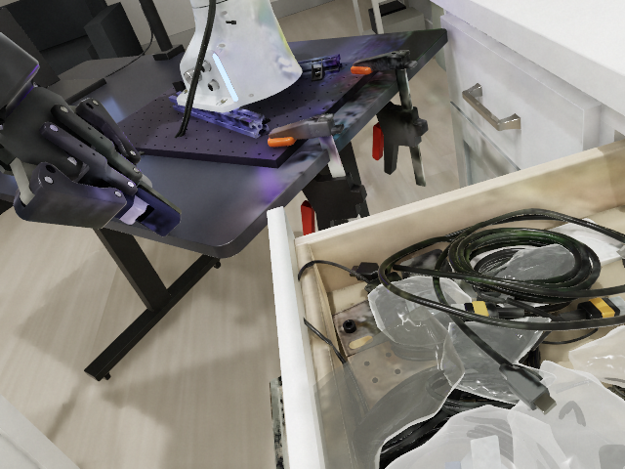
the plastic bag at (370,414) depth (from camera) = 34cm.
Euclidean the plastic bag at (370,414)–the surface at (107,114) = 29cm.
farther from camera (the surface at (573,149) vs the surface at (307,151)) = The surface at (307,151).
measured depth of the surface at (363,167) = 228cm.
